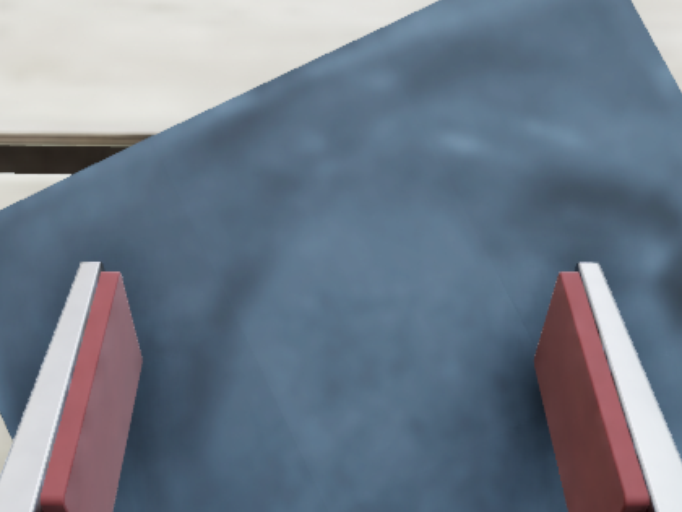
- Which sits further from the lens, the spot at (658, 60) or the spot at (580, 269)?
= spot at (658, 60)
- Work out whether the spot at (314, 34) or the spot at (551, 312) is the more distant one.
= spot at (314, 34)
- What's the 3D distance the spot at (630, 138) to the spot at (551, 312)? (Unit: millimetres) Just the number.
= 41
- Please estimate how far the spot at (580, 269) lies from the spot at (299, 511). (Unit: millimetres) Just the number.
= 65
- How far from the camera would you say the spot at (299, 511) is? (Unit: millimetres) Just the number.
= 145
